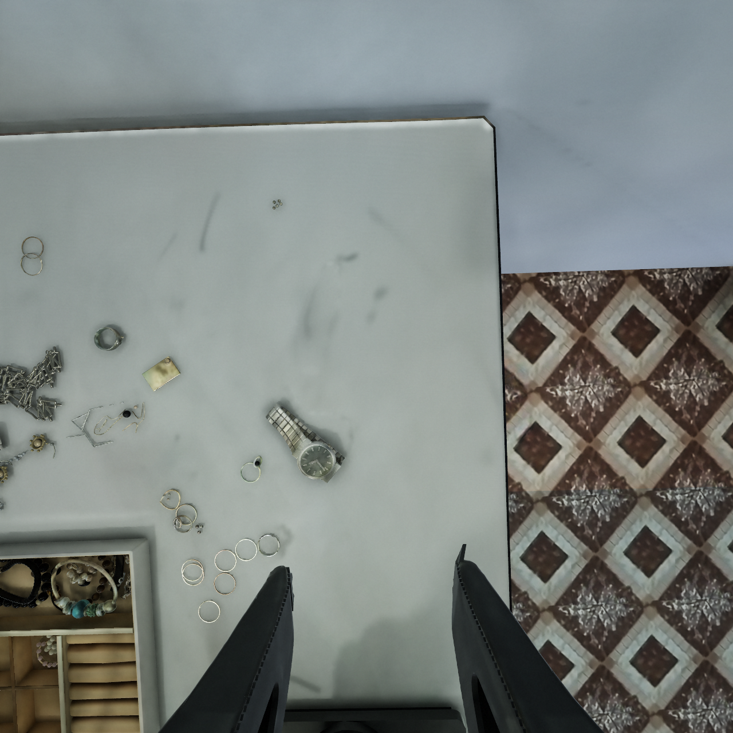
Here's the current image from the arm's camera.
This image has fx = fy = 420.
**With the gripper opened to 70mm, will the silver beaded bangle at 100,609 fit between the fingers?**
Yep.

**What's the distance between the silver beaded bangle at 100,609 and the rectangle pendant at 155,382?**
196mm.

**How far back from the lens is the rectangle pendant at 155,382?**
370mm.

